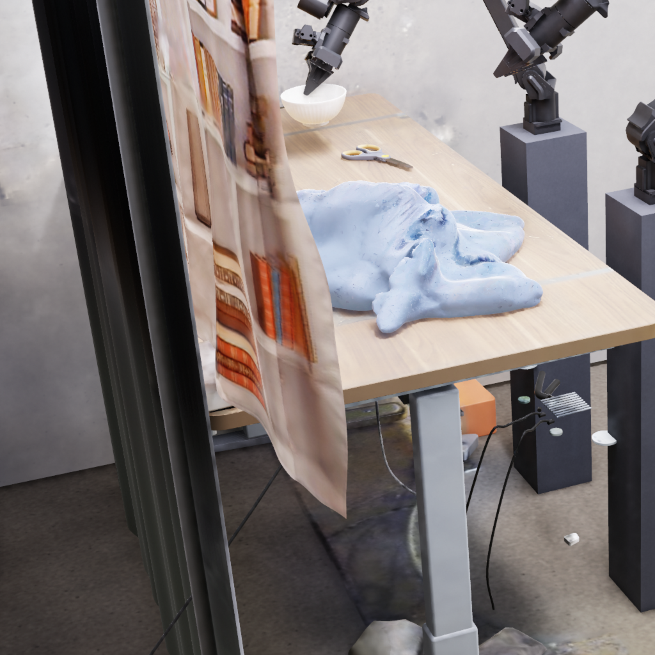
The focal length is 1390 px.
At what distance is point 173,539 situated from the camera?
235.9 cm

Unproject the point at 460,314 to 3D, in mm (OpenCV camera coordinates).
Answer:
(205, -20, 2145)

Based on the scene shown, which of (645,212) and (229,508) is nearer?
(645,212)

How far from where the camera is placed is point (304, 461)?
5.483 ft

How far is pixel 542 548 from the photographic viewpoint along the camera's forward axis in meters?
3.08

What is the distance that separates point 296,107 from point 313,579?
40.38 inches

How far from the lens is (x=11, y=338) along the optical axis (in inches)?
133.22

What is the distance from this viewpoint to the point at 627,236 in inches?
100.24

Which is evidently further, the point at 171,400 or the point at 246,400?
the point at 246,400

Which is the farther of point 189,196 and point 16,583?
point 16,583

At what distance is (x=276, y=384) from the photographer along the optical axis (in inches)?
65.34

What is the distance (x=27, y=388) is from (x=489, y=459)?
3.804 ft

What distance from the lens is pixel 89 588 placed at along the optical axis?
310.1 centimetres

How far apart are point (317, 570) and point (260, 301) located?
1.57m

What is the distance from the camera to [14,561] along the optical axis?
322.8 centimetres

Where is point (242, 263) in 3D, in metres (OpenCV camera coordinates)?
(-0.100, -0.076, 1.640)

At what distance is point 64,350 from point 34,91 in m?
0.65
